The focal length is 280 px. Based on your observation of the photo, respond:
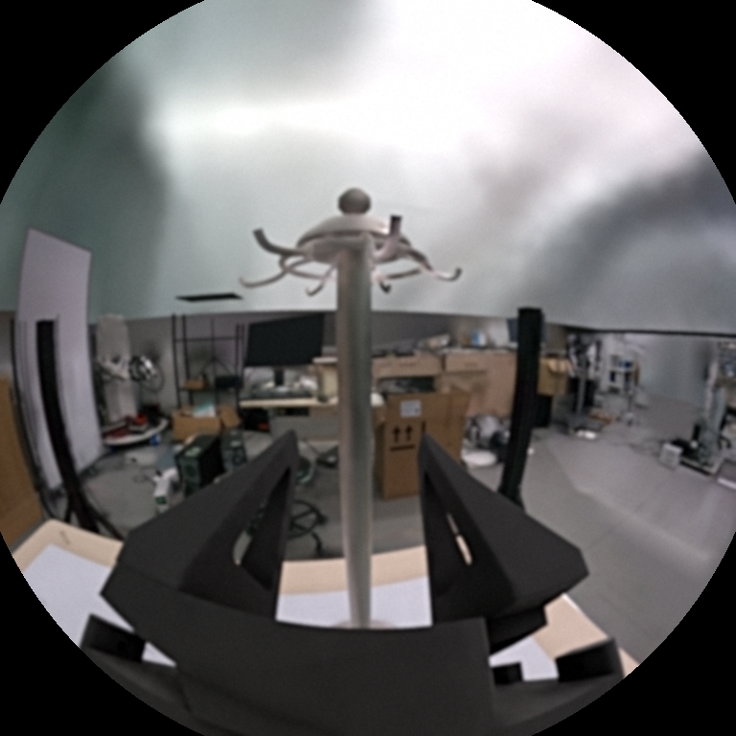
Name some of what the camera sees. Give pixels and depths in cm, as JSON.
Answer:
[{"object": "metal utensil stand", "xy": [335, 235], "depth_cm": 10.6}, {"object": "black stool", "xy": [321, 520], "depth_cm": 129.5}, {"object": "small computer", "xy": [233, 441], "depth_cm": 157.4}, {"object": "keyboard", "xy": [271, 398], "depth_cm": 144.7}]

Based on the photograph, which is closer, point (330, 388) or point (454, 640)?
point (454, 640)

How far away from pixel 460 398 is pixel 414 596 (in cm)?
141.5

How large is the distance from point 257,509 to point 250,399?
1480 mm

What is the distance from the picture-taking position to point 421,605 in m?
0.28

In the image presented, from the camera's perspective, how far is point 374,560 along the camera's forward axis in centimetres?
39.7

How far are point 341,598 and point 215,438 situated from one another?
1554mm

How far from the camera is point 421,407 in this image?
1550 mm

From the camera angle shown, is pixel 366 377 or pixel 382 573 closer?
pixel 366 377

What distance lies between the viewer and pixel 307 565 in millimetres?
375

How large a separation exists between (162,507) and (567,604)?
70.00 inches

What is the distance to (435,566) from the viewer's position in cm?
7.6

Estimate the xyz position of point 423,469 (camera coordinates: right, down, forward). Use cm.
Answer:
(2.1, 3.8, 9.9)

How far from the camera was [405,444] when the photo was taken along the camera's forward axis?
1.54m

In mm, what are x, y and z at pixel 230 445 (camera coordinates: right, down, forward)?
(-843, 473, 1513)

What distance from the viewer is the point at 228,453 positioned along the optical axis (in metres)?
1.46

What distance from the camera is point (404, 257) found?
0.13m

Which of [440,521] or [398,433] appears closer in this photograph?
[440,521]
